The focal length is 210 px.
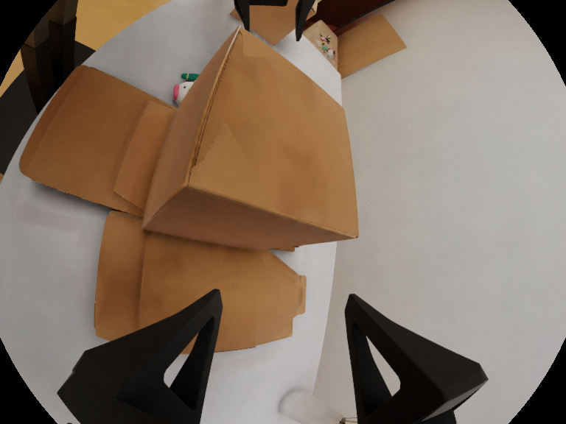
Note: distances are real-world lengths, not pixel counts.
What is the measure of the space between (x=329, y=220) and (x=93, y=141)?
9.90 inches

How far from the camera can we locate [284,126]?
0.141m

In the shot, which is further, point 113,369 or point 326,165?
point 326,165

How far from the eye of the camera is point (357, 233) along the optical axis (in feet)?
0.603

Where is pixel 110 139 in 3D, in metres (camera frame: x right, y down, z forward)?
(-0.191, -0.081, 0.173)

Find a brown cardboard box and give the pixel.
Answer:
(259,163)

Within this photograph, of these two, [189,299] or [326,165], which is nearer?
[326,165]

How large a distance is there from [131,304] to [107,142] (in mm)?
177

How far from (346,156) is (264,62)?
11.7 cm

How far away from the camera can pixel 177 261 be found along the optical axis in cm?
21.6

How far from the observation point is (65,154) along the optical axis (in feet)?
0.427

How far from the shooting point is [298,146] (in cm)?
14.7

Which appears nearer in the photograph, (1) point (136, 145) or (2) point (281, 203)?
(2) point (281, 203)

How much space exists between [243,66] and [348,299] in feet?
0.536

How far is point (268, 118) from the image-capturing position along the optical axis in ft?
0.432

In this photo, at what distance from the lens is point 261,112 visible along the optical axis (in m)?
0.128

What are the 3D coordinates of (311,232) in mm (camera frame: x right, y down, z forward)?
(22, 17, 167)

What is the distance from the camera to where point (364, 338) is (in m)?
0.085
